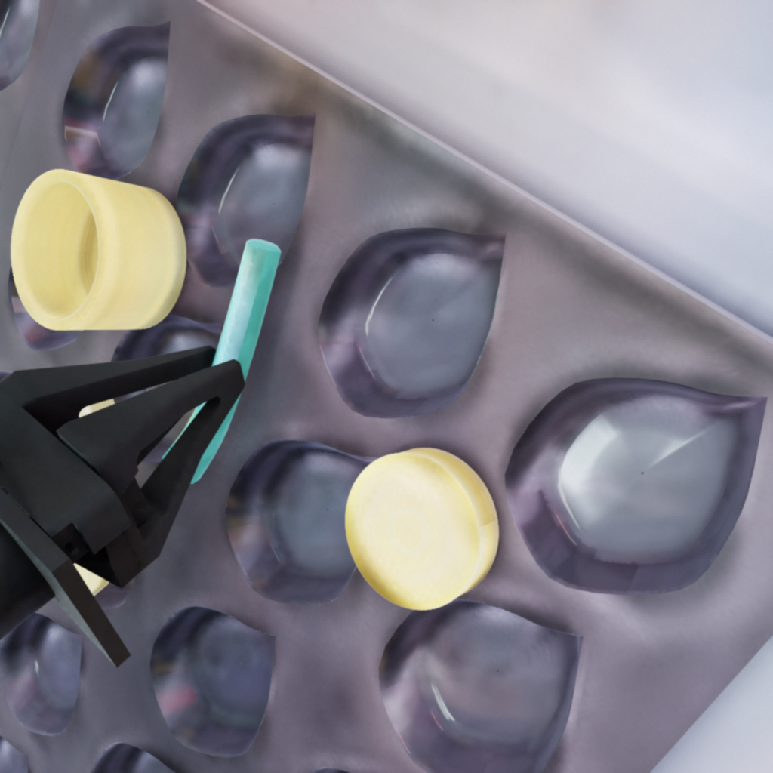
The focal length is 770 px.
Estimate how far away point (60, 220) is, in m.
0.354
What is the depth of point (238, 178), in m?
0.352
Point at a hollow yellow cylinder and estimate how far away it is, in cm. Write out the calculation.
Location: (75, 269)
Edges: (10, 249), (186, 249)
Size in the image = 186 - 10 = 176 px
Actual size ~ 7.9 cm
Depth = focal length * actual size / size in the image = 770 * 7.9 / 176 = 34.6 cm
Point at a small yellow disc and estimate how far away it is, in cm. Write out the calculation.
Location: (419, 546)
Edges: (380, 458), (462, 594)
Size in the image = sqrt((462 - 380)**2 + (594 - 458)**2) = 159 px
Actual size ~ 5.5 cm
Depth = focal length * actual size / size in the image = 770 * 5.5 / 159 = 26.6 cm
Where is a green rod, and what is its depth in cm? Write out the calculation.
Location: (233, 346)
Edges: (230, 304), (264, 313)
Size in the image = sqrt((264 - 230)**2 + (313 - 304)**2) = 35 px
Actual size ~ 1.4 cm
Depth = focal length * actual size / size in the image = 770 * 1.4 / 35 = 30.8 cm
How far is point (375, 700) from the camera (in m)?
0.304
